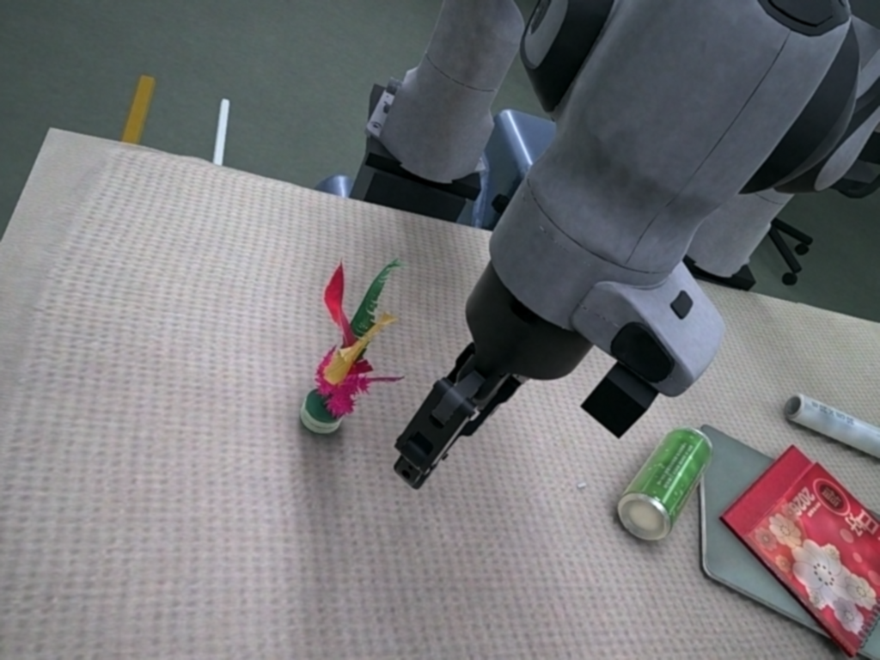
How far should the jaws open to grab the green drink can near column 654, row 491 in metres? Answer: 0.054 meters, roughly.
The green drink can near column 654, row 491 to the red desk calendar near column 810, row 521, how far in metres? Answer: approx 0.243 meters
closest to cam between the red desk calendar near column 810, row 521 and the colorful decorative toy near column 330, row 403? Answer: It looks like the colorful decorative toy is nearer.
